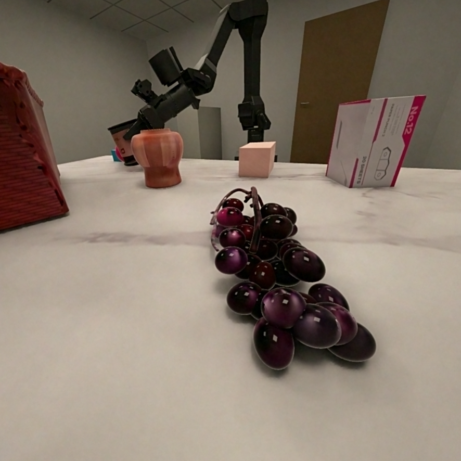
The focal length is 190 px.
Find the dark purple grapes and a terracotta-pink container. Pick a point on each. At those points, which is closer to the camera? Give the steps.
Dark purple grapes: at (292, 309), depth ≈ 8.6 cm
Terracotta-pink container: at (155, 148), depth ≈ 32.1 cm
Comparison: 8.6 < 32.1
Closer to the camera: dark purple grapes
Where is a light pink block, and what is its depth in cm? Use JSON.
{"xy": [250, 163], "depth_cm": 38.1}
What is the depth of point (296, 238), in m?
0.19
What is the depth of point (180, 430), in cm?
7.4
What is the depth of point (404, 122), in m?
0.26
